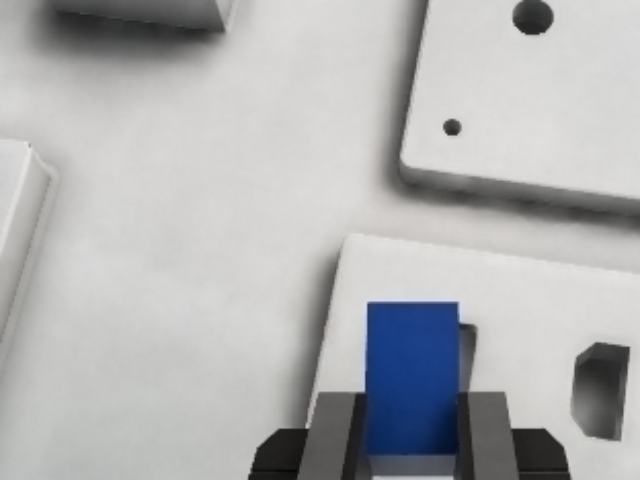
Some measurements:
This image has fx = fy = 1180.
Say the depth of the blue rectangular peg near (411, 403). 15.5 centimeters, roughly.
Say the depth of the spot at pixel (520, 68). 24.7 centimeters, roughly.
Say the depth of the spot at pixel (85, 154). 25.7 centimeters, roughly.
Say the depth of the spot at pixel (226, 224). 24.8 centimeters, roughly.
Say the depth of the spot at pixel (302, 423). 23.1 centimeters, roughly.
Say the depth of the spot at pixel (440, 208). 24.5 centimeters, roughly.
